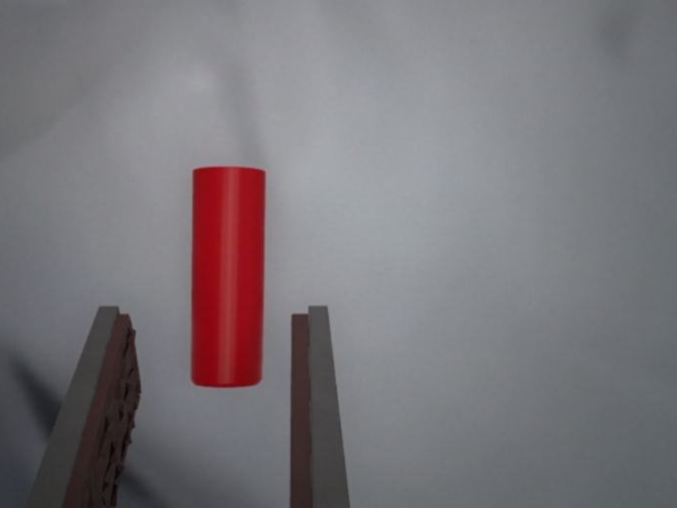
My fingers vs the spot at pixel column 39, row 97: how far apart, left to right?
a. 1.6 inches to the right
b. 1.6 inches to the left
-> b.
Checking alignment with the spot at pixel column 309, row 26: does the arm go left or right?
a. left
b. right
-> b.
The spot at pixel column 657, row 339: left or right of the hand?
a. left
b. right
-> b.
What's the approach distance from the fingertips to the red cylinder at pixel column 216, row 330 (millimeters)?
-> 9 millimeters
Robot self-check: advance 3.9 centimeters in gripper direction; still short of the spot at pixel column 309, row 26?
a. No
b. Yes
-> b.
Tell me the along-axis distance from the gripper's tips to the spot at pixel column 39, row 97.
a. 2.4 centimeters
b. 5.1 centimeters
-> b.
